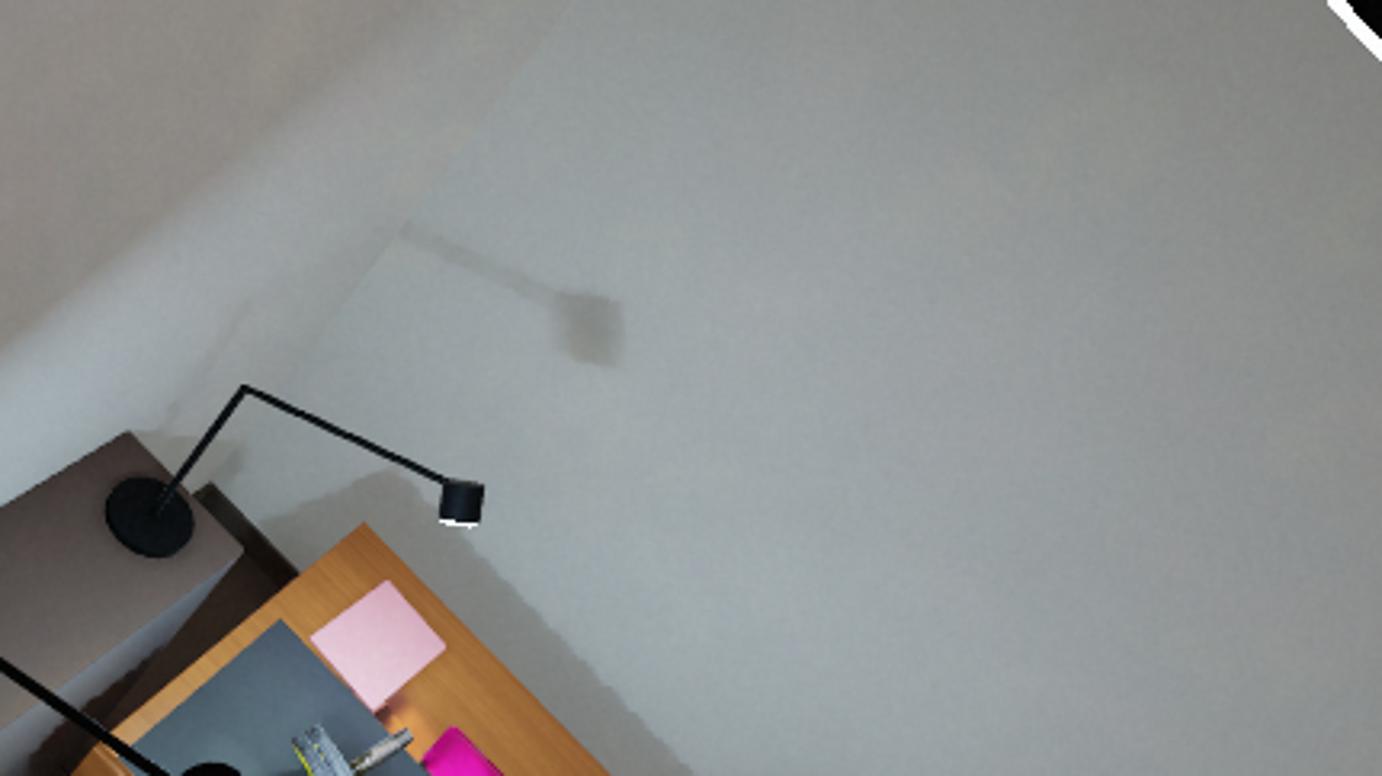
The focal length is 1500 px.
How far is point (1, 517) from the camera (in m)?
2.171
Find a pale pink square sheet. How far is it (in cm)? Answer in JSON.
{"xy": [367, 652], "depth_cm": 237.5}
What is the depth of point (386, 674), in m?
2.370
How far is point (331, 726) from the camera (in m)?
2.259
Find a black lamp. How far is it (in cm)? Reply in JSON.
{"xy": [165, 514], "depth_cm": 232.1}
